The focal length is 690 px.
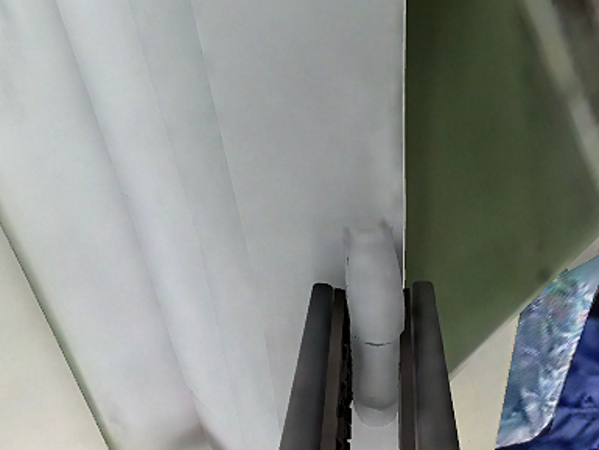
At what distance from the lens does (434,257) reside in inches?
9.86

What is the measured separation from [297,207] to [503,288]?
0.18 m

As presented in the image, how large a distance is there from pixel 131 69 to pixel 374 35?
61 millimetres

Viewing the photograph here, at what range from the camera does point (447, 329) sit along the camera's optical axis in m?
0.28

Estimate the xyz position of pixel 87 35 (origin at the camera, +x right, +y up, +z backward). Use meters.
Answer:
(-0.042, 0.038, -0.149)

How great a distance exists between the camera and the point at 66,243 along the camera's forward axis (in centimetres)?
18.4

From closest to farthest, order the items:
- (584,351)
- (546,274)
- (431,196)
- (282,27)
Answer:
(282,27), (431,196), (546,274), (584,351)

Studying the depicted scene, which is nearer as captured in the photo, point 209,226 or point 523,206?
point 209,226

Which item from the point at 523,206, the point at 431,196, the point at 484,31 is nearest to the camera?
the point at 484,31

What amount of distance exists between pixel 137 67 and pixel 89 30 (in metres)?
0.02

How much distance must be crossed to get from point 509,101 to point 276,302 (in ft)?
0.42

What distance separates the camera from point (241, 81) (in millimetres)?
107

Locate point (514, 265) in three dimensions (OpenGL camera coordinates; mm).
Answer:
(89, -16, -274)

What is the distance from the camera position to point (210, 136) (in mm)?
119

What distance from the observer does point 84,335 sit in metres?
0.20

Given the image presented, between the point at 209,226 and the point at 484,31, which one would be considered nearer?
the point at 209,226

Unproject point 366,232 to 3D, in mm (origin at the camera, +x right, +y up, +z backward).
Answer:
(12, -1, -117)

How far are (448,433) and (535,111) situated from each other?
0.16 m

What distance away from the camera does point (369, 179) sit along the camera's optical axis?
0.11 meters

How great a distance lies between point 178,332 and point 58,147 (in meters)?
0.06

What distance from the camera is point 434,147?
0.729 feet

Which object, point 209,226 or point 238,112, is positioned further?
point 209,226

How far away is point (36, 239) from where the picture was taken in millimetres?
180
